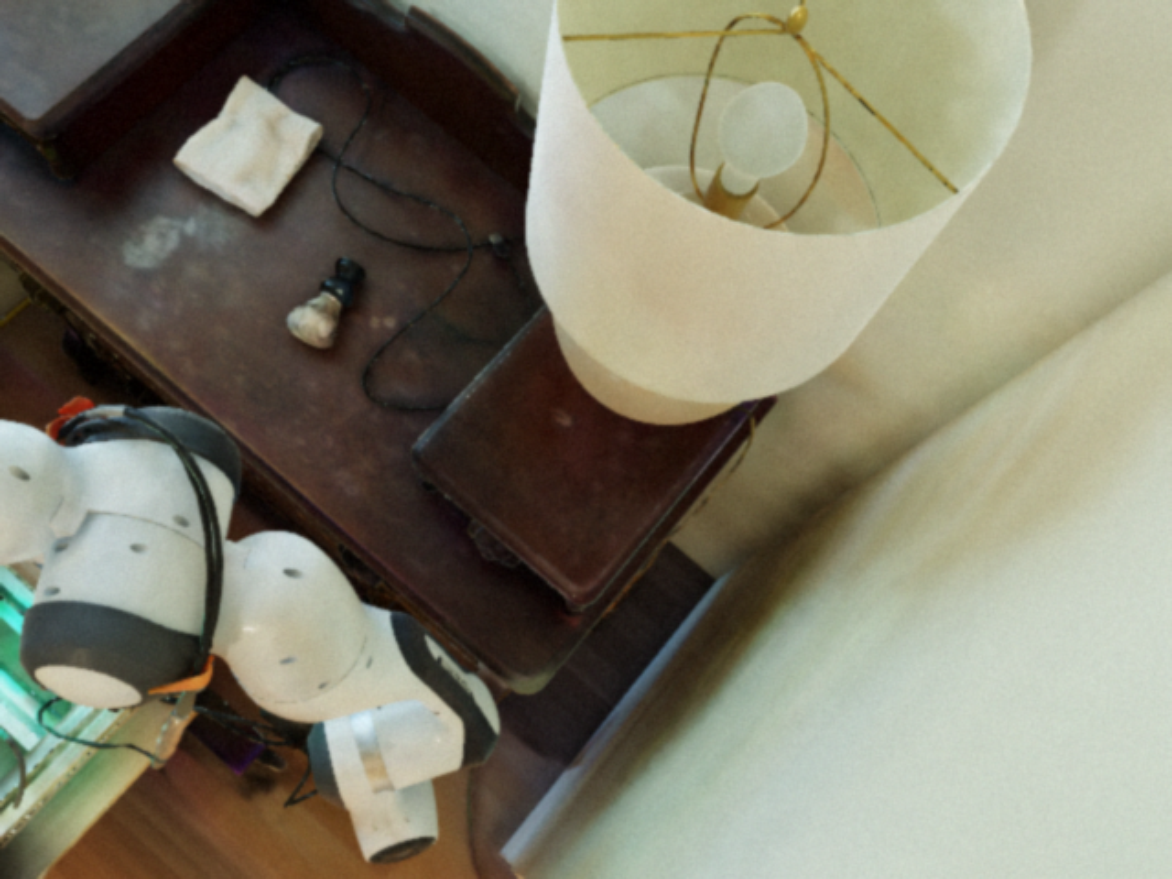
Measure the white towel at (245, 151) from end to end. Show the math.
Real size ≈ 13.8 cm
Edges: (214, 192), (282, 104)
Size in pixels = √((282 - 214)² + (192 - 104)²) = 111 px
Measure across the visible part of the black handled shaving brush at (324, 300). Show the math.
Real size ≈ 10.7 cm
Edges: (304, 340), (346, 258)
Size in pixels = √((346 - 304)² + (340 - 258)²) = 92 px
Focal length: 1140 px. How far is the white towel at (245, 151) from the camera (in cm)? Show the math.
Distance = focal length × real size / size in pixels = 1140 × 13.8 / 111 = 141.7 cm
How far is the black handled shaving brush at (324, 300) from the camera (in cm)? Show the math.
Distance = focal length × real size / size in pixels = 1140 × 10.7 / 92 = 132.6 cm
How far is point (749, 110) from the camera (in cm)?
75.0
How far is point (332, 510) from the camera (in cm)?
124.5
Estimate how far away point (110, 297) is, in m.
1.279
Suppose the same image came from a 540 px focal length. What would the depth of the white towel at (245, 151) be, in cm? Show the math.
Distance = focal length × real size / size in pixels = 540 × 13.8 / 111 = 67.1 cm
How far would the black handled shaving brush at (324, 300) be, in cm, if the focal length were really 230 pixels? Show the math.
Distance = focal length × real size / size in pixels = 230 × 10.7 / 92 = 26.8 cm
